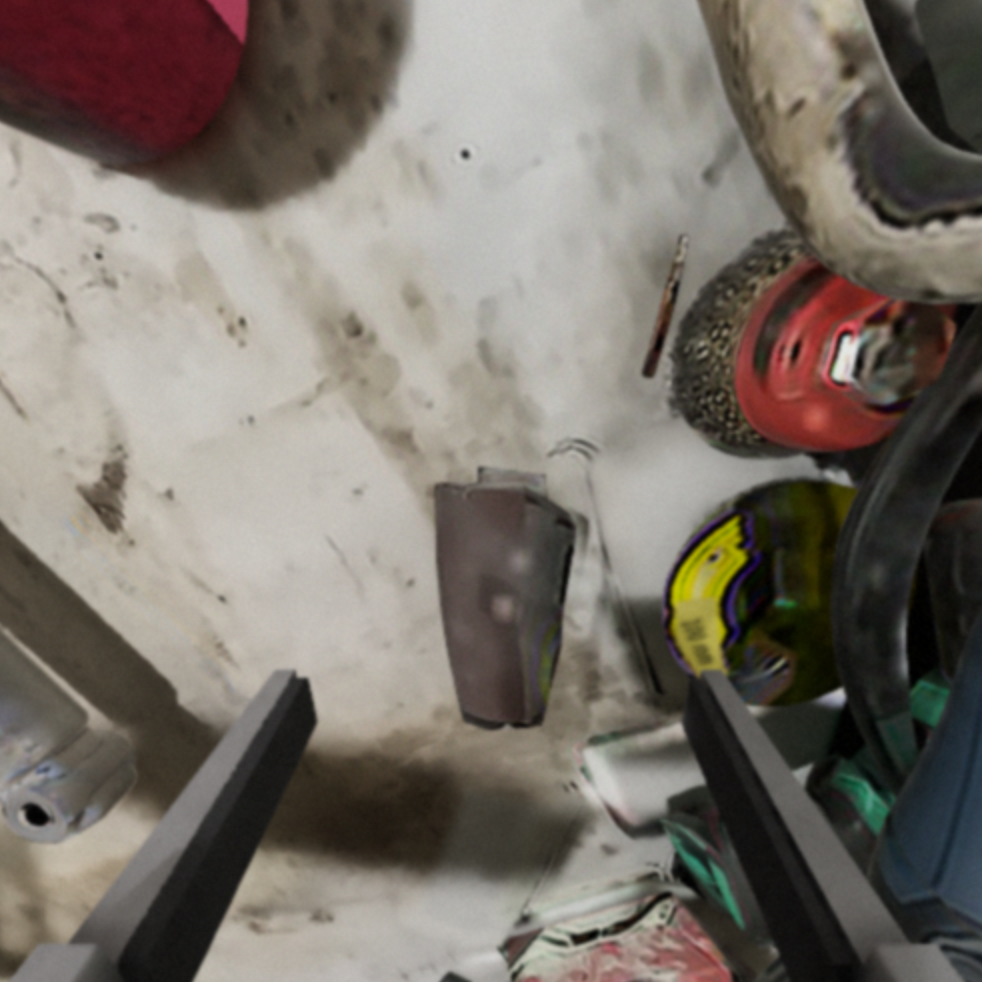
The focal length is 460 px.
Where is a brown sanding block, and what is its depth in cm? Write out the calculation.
Location: (493, 631)
Endpoints: (503, 470), (511, 729)
Apparent size = √((511 − 503)² + (729 − 470)²) = 259 px
Real size ≈ 11.1 cm
Depth = focal length × real size ÷ apparent size = 460 × 11.1 ÷ 259 = 19.7 cm
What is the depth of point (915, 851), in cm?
11.6
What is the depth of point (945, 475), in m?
0.12
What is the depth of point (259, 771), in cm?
7.4
